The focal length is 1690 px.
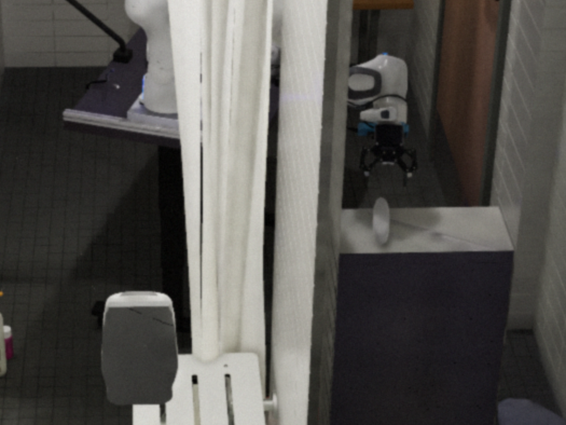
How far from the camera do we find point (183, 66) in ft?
13.673

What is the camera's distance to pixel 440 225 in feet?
14.451

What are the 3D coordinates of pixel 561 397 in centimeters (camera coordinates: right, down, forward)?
(86.5, 57.5, 526.8)

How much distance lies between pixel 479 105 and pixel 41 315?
161.7 centimetres

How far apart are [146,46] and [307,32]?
1.935m

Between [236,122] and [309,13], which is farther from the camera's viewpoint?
[236,122]

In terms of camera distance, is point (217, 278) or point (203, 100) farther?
point (217, 278)

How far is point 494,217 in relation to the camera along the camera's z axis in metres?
4.449

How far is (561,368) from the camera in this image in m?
5.262

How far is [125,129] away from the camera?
491.9 cm

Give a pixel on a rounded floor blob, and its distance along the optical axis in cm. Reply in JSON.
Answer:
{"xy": [526, 415], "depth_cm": 517.4}

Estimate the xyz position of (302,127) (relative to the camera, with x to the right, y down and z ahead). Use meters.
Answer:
(0.042, -0.184, 3.674)

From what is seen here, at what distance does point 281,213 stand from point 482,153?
1.474 m

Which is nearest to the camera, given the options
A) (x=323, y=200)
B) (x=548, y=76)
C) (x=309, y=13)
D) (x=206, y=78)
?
(x=309, y=13)

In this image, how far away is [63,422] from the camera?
5158 millimetres

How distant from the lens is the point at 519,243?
17.909 feet

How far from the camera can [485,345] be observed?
446.7cm

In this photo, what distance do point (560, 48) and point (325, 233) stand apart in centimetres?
108.1
